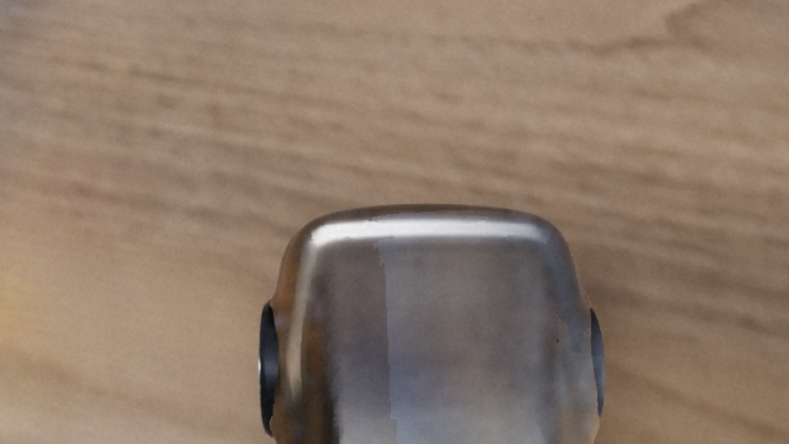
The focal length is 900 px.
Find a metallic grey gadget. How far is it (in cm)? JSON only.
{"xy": [494, 330], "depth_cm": 9.7}
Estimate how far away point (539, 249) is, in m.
0.10
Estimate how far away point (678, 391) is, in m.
0.16
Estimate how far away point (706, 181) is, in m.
0.17
